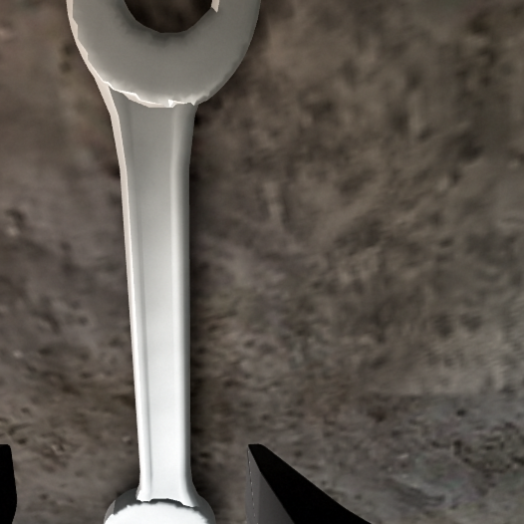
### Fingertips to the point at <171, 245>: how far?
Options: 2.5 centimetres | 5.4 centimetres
5.4 centimetres

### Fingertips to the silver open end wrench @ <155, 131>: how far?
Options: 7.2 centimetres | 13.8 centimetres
7.2 centimetres

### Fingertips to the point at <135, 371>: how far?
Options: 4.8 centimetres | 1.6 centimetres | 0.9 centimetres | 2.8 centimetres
4.8 centimetres

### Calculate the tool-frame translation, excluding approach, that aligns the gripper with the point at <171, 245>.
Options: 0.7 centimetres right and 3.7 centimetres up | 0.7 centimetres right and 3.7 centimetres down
0.7 centimetres right and 3.7 centimetres up

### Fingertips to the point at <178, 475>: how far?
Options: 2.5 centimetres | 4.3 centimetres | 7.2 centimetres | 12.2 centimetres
7.2 centimetres

